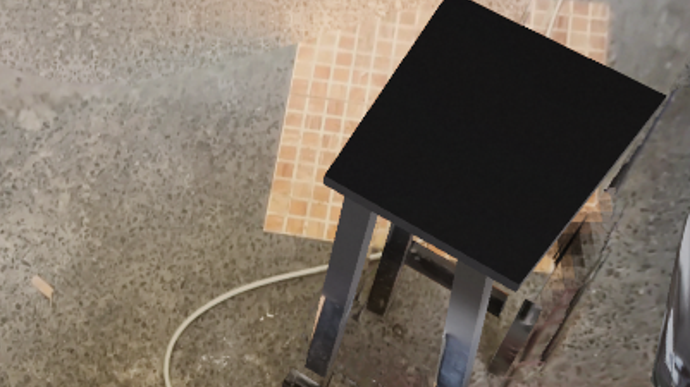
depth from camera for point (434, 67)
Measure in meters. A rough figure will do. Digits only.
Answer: 1.6
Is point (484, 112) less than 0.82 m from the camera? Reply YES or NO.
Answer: NO
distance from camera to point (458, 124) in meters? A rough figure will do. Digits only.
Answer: 1.5
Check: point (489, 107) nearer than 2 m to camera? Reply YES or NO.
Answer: YES
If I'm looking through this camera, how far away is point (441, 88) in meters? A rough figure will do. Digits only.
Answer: 1.6
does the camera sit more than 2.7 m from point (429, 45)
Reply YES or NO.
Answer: NO
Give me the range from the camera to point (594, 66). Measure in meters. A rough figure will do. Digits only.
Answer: 1.6
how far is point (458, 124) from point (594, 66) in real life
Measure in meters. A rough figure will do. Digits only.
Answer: 0.2
